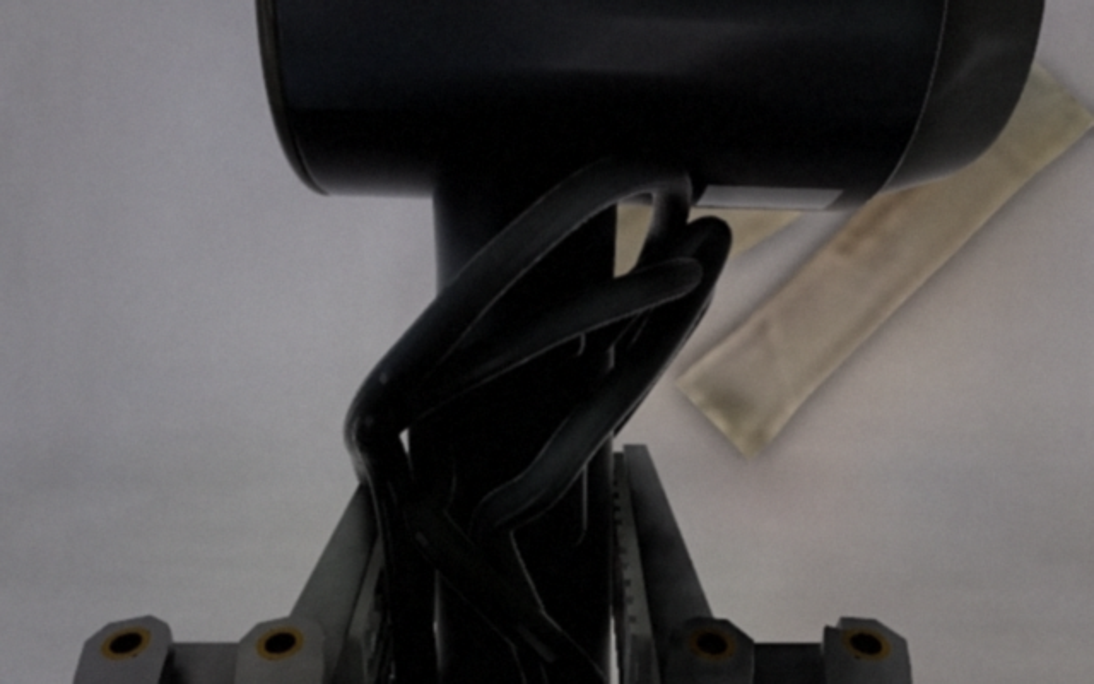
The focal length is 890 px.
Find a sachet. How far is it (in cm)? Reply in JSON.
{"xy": [775, 353], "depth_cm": 37.3}
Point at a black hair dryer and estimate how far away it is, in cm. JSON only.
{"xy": [405, 366], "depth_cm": 12.2}
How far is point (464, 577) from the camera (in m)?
0.13
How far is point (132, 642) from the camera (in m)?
0.12
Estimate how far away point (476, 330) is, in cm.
14.7
